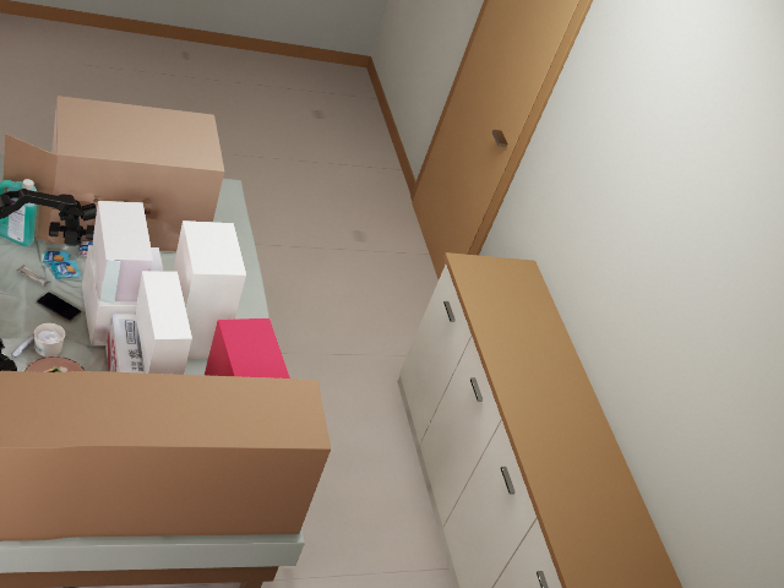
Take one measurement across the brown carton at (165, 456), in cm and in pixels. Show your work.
Real size ≈ 55.9 cm
Endpoints: (165, 373), (165, 535)
Size in pixels = 535 - 373 = 162 px
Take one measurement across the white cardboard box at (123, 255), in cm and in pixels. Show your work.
Real size ≈ 38.9 cm
Endpoints: (116, 202), (129, 301)
Size in pixels = sqrt((129 - 116)^2 + (301 - 202)^2) = 100 px
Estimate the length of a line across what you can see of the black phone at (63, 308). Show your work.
Real size ≈ 16.6 cm
Endpoints: (42, 296), (76, 317)
Size in pixels = sqrt((76 - 42)^2 + (317 - 296)^2) = 40 px
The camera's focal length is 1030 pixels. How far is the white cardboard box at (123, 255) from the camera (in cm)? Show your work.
Distance from the camera = focal length * real size / size in pixels = 1030 * 38.9 / 100 = 400.7 cm
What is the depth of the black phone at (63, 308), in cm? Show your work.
Distance from the camera = focal length * real size / size in pixels = 1030 * 16.6 / 40 = 427.4 cm
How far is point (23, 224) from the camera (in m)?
4.183
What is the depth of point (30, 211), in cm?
414.0
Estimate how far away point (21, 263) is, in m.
4.188
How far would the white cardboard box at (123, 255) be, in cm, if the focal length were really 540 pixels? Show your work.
Distance from the camera = focal length * real size / size in pixels = 540 * 38.9 / 100 = 210.1 cm
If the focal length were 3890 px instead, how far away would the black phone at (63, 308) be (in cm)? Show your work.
Distance from the camera = focal length * real size / size in pixels = 3890 * 16.6 / 40 = 1614.4 cm
